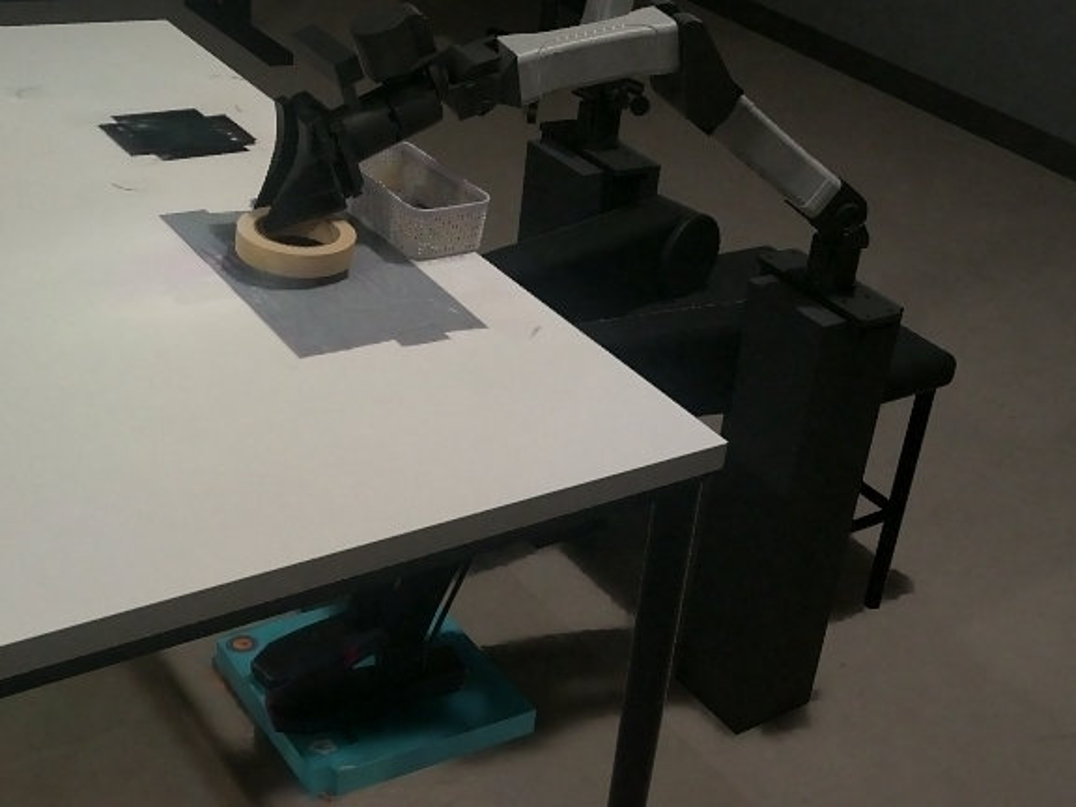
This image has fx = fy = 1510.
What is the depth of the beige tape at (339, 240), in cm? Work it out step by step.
True size ~ 10.9 cm
Opposite edges: (235, 237), (354, 251)
Size in the image = sqrt((354 - 235)**2 + (251 - 237)**2) = 120 px
Distance from the camera = focal length * true size / size in the image = 1510 * 10.9 / 120 = 137.2 cm
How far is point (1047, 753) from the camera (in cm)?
218.0
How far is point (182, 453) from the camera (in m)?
1.145
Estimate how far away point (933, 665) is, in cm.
231.9
